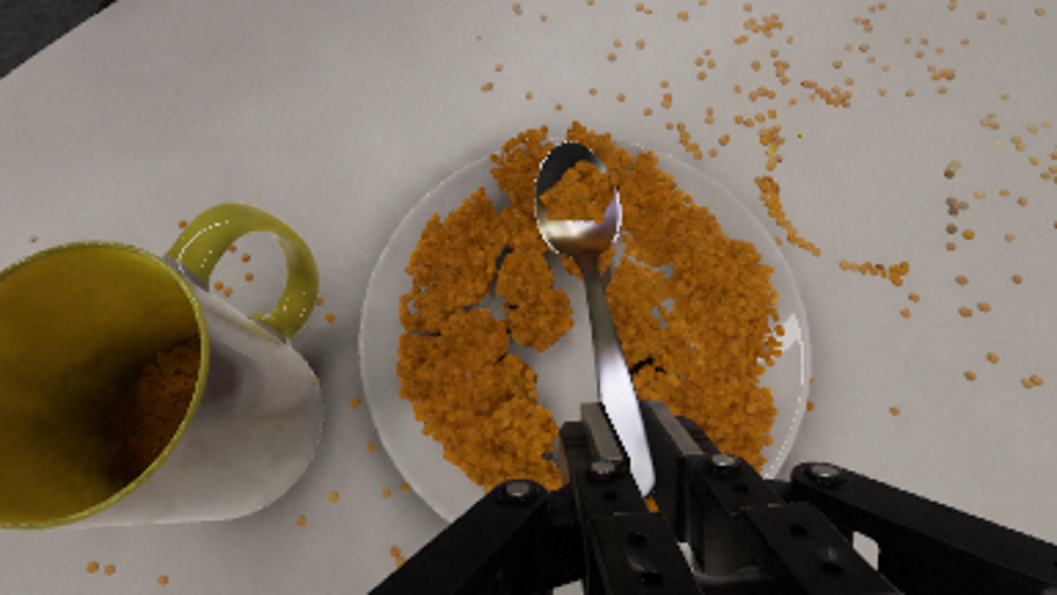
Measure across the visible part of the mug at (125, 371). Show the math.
Physical size ≈ 8.3 cm
Edges: (118, 243), (135, 522)
Size in the image = √((135 − 118)² + (522 − 243)²) = 280 px
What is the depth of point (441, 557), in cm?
9.4
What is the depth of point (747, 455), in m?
0.221
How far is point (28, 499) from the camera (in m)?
0.168
